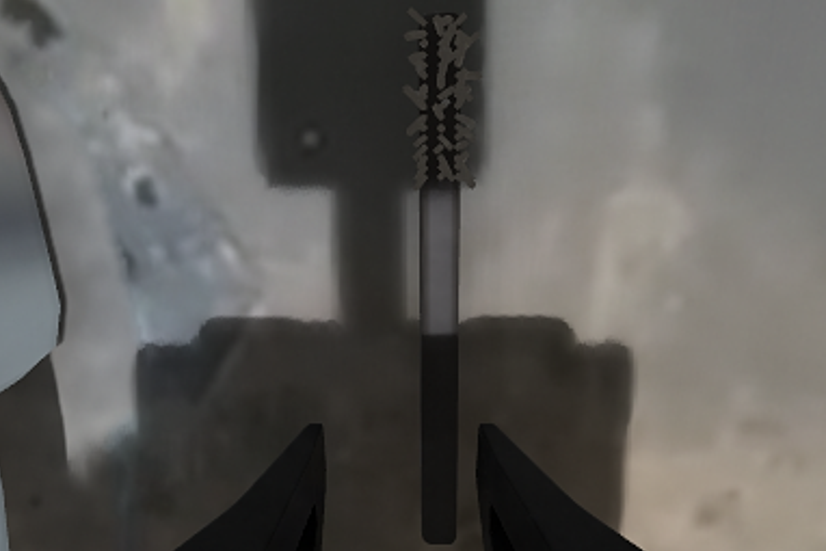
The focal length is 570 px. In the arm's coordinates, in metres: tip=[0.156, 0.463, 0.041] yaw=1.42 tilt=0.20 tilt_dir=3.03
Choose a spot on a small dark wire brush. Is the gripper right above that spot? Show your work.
Small dark wire brush: at (440, 305)
Going straight down, the gripper lands at: (400, 420)
Offset right in the image ≈ 0.008 m
Offset up in the image ≈ 0.028 m
Image right, in the arm's axes = (cos(yaw), sin(yaw)) = (cos(1.42), sin(1.42)) = (0.150, 0.989)
Image up, in the arm's axes = (-sin(yaw), cos(yaw)) = (-0.989, 0.150)
Move = offset right × image right + offset up × image up = 0.008 × (0.150, 0.989) + 0.028 × (-0.989, 0.150) = (-0.026, 0.012) m
Goal = tip + move = (0.156, 0.463) + (-0.026, 0.012) = (0.130, 0.475) m
Distance to move = √((-0.026)² + 0.012²) = 0.029 m
Lined up (within 0.02 m)? 0.029 ≥ 0.02, so no
